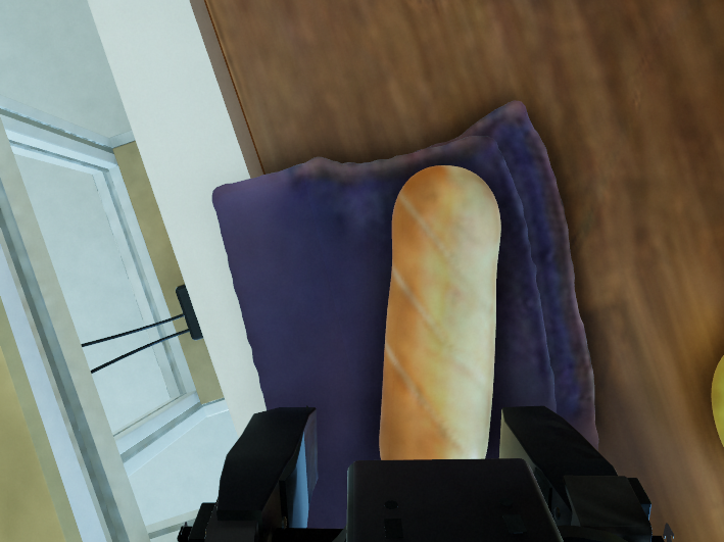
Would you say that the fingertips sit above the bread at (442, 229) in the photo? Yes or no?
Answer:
no
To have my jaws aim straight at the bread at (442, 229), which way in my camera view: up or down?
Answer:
up
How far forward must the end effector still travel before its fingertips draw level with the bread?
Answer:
1.1 inches
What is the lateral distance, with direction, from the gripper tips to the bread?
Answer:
0.4 inches right
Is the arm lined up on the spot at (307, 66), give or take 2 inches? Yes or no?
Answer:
no
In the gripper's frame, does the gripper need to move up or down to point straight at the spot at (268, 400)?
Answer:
down
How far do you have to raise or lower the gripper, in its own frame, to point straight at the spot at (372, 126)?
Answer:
2.7 inches up
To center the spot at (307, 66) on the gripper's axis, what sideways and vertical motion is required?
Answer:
1.2 inches left and 3.4 inches up
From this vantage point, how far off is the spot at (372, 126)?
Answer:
8.6 inches
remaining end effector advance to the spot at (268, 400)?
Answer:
1.4 inches
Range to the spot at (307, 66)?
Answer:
8.6 inches
